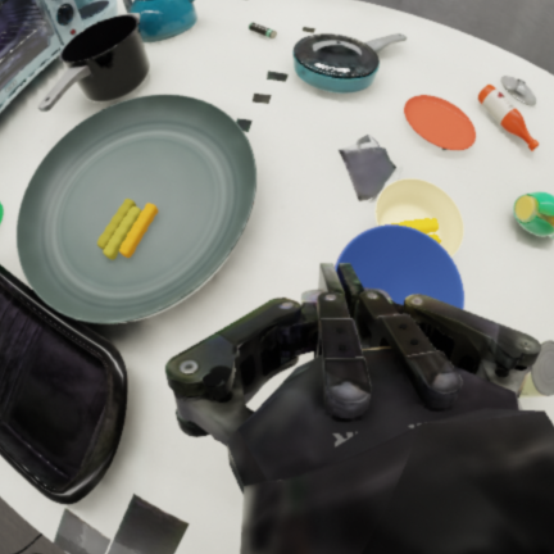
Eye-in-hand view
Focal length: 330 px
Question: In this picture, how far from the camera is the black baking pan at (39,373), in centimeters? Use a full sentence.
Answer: The camera is separated from the black baking pan at (39,373) by 23.6 cm.

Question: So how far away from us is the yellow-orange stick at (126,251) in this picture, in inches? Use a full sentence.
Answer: The z-distance from the camera to the yellow-orange stick at (126,251) is 10.2 in.

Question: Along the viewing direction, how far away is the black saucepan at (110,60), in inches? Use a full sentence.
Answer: The black saucepan at (110,60) appears at a camera distance of 11.5 in.

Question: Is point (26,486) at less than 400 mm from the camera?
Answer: Yes.

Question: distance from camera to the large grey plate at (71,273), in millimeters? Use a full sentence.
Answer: The large grey plate at (71,273) has a depth from the camera of 263 mm.

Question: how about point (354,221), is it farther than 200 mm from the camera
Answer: Yes.

